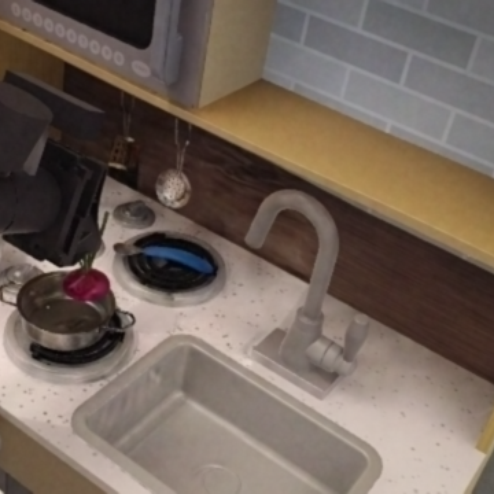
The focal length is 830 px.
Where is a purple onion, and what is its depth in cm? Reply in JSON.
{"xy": [77, 284], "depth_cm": 81.4}
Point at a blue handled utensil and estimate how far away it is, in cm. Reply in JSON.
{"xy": [187, 258], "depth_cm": 95.6}
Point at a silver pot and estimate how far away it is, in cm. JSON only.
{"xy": [85, 327], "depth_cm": 85.6}
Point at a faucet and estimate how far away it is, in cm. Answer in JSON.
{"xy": [328, 233], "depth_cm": 78.1}
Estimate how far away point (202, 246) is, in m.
1.02
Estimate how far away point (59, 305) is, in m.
0.88
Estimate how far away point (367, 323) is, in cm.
80.5
